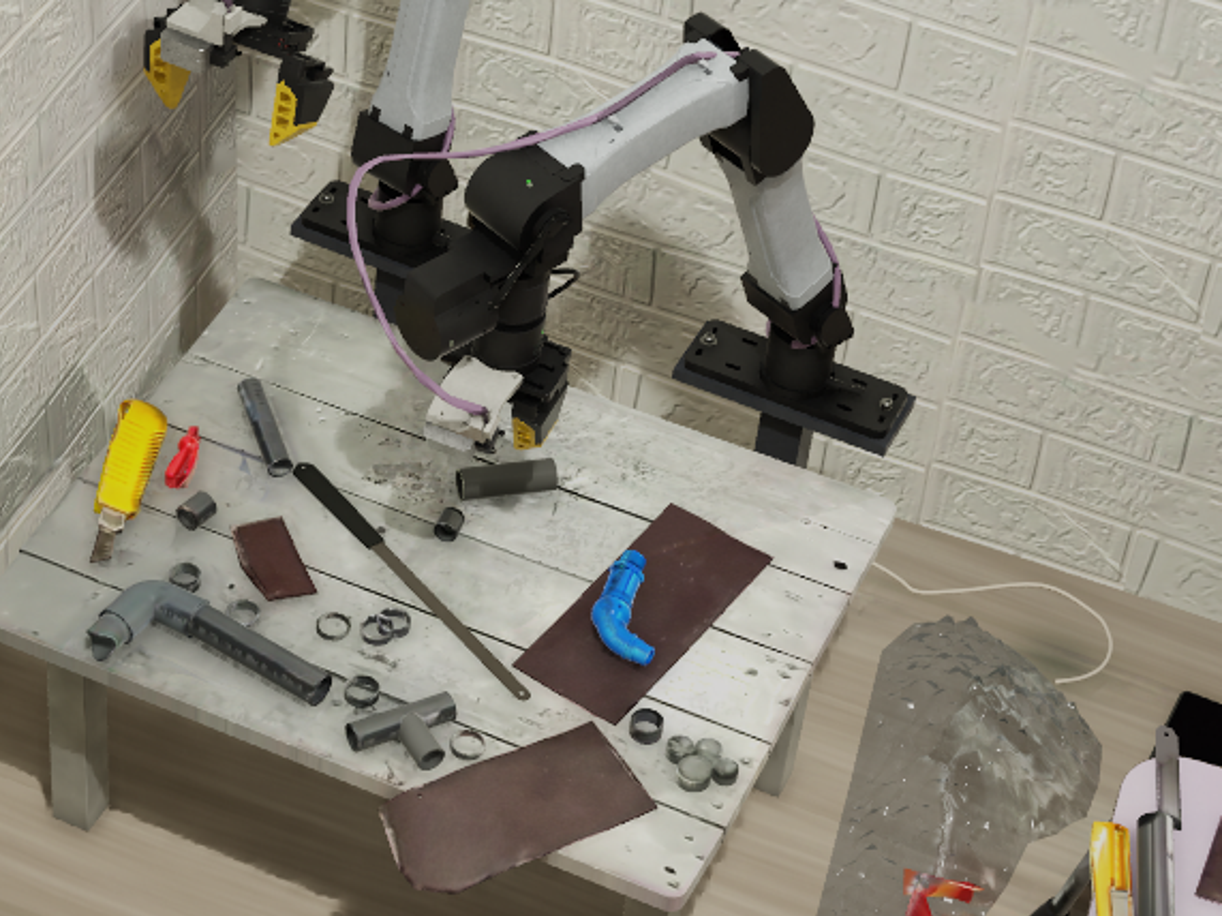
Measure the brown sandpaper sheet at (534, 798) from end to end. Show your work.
Physical size ≈ 20.4 cm
Edges: (394, 857), (624, 761)
Size in pixels = √((624 - 394)² + (857 - 761)²) = 249 px
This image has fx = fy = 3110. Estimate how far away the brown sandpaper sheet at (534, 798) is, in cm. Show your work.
Depth = focal length × physical size / size in pixels = 3110 × 20.4 / 249 = 254.8 cm
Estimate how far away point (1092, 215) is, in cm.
288.2
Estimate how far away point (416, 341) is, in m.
2.408
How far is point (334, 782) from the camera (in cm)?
288.7
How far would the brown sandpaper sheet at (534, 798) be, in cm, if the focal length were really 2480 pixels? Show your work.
Depth = focal length × physical size / size in pixels = 2480 × 20.4 / 249 = 203.2 cm
